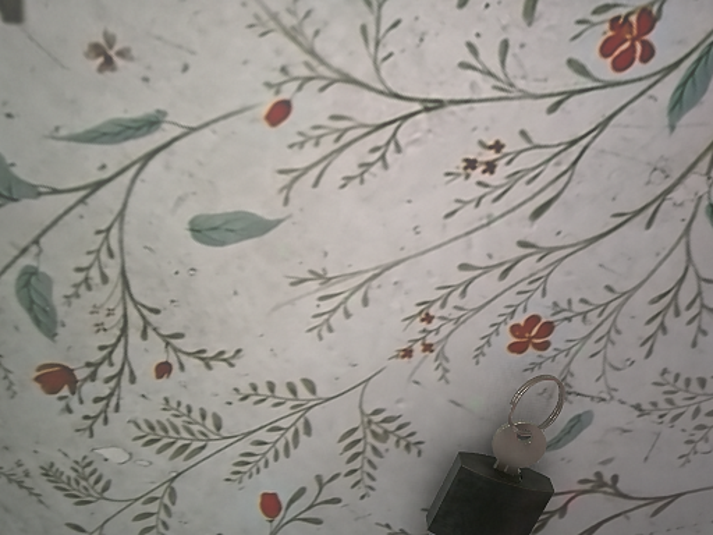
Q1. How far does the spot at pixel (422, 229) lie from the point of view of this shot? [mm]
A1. Roughly 228 mm from the viewpoint.

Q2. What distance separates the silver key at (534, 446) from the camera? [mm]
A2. Depth: 251 mm.

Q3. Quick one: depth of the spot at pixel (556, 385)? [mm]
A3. Roughly 252 mm from the viewpoint.

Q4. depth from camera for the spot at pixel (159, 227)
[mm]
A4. Roughly 225 mm from the viewpoint.

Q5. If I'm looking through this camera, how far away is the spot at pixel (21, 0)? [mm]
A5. Depth: 199 mm.

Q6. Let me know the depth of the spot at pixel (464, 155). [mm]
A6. 220 mm, roughly.

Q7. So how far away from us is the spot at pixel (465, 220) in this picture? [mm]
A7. It's roughly 228 mm from the lens.

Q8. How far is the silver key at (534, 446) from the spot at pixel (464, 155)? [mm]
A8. Best guess: 95 mm.

